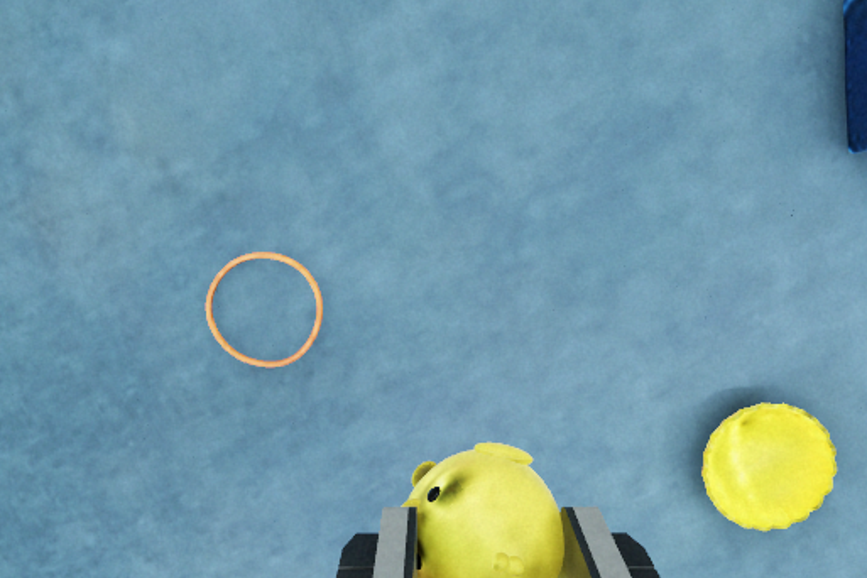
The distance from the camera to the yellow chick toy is 0.122 m.
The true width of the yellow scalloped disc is 0.050 m.
